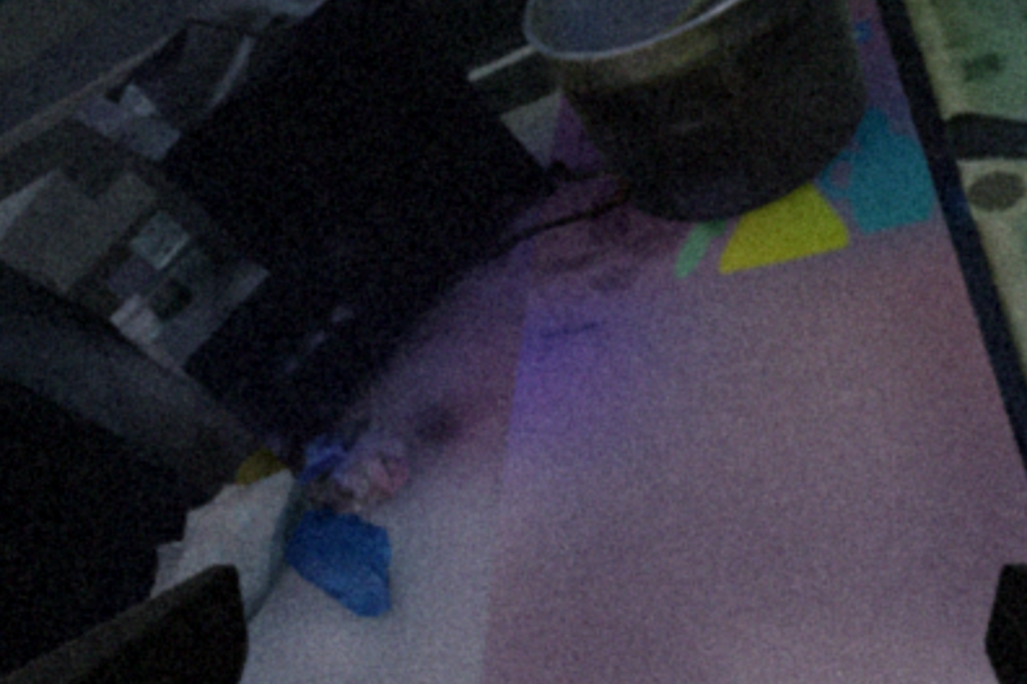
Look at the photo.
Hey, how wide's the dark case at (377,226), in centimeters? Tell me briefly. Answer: Approximately 20.4 cm.
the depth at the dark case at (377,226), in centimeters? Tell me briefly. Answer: Depth: 37.9 cm.
